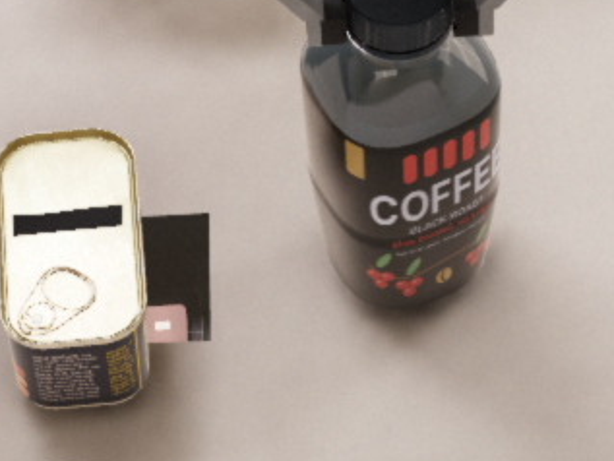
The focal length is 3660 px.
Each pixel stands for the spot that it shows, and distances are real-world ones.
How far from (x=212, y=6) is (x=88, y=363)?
0.205 metres

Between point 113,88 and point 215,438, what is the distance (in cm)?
17.5

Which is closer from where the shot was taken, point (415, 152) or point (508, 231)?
point (415, 152)

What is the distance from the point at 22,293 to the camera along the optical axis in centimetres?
137.8

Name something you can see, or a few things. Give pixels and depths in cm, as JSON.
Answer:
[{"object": "tin", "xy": [49, 217], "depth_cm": 139.7}, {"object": "coffee bottle", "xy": [399, 194], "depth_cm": 134.9}]

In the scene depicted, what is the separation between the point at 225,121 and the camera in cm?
148.2

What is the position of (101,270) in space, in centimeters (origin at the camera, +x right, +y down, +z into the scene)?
(-7.8, 1.5, 138.3)

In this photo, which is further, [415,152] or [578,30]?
[578,30]

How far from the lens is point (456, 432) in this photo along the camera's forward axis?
4.569 ft

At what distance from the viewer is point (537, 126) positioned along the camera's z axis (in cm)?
147.5

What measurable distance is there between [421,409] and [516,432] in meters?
0.037

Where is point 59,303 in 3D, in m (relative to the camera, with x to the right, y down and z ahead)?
(-0.093, 0.027, 1.375)

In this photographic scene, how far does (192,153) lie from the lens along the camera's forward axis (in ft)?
4.832

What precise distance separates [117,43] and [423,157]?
0.216m

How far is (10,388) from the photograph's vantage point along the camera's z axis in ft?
4.629

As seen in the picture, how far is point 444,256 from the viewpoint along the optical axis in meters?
1.395

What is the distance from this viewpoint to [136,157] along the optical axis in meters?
1.473

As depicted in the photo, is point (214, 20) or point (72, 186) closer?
point (72, 186)
